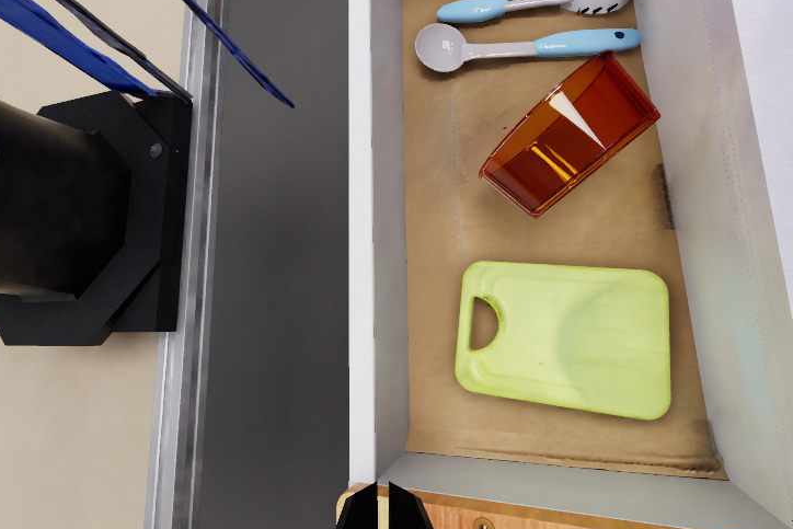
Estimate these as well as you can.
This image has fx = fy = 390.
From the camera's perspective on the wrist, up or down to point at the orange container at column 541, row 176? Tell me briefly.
Up, as the camera sees it.
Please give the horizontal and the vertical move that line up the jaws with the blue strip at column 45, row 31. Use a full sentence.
5.7 inches to the left and 6.5 inches up should do it.
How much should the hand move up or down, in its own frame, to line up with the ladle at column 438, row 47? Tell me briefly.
It's 7.8 inches up.
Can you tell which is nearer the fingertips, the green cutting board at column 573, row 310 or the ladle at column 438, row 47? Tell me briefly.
The closer one is the green cutting board.
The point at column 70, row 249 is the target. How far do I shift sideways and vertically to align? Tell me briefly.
About 6.2 inches to the left and 2.6 inches up.
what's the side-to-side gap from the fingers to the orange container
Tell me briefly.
About 3.0 inches to the right.
